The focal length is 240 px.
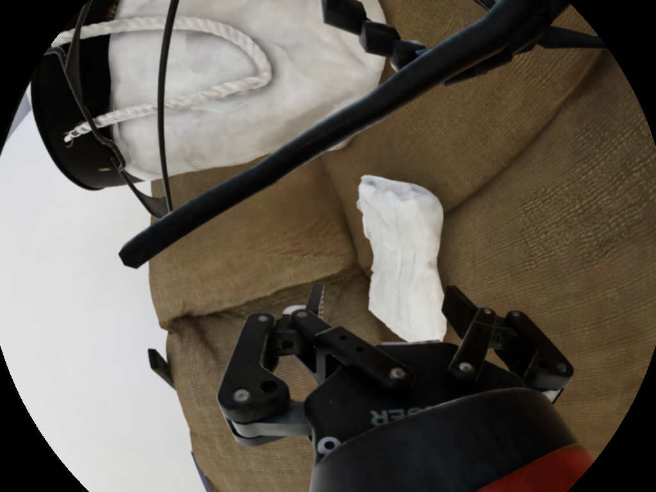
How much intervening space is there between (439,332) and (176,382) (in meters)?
0.42

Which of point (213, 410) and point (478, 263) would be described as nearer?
point (478, 263)

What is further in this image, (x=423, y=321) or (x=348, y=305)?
(x=348, y=305)

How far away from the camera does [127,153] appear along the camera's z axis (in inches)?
7.69

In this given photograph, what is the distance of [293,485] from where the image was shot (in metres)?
0.21

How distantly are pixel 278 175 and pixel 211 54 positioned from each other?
0.851 feet

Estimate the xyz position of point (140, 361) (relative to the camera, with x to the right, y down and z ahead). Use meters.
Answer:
(-0.540, 0.333, 0.471)

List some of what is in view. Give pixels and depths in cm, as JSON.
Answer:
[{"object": "white cloth", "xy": [405, 236], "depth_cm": 22.4}, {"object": "black hanger", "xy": [153, 209], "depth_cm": 25.5}]

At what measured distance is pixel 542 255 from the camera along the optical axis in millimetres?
144

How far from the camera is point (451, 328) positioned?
0.24 metres

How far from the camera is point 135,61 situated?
0.14 metres

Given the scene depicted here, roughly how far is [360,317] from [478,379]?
28.8 cm

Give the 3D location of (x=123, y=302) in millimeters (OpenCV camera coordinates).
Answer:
(-635, 174, 527)

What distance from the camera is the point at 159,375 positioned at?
303 millimetres

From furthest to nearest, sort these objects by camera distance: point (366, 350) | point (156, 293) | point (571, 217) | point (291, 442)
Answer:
point (156, 293) → point (291, 442) → point (571, 217) → point (366, 350)

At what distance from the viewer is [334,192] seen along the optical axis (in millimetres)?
438

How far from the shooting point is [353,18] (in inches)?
1.17

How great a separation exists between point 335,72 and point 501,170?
0.672ft
